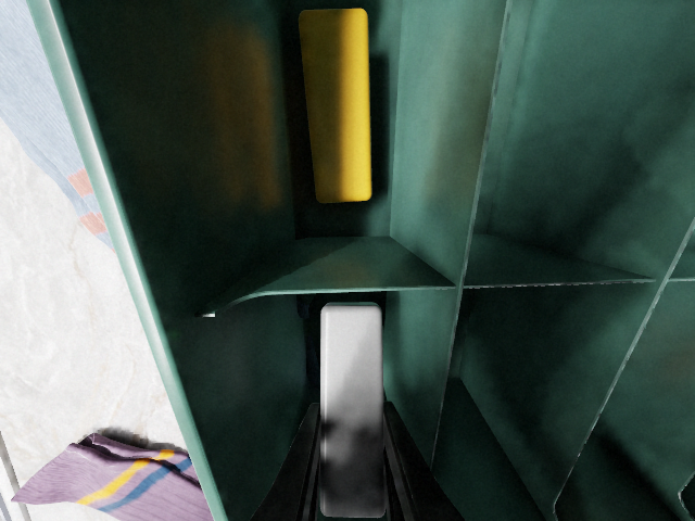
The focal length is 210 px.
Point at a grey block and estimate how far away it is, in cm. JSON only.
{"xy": [352, 338], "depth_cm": 7.7}
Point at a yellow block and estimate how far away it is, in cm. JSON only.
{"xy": [346, 157], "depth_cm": 8.5}
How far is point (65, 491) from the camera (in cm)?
16.7
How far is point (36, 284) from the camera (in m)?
0.124
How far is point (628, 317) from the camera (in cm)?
6.3
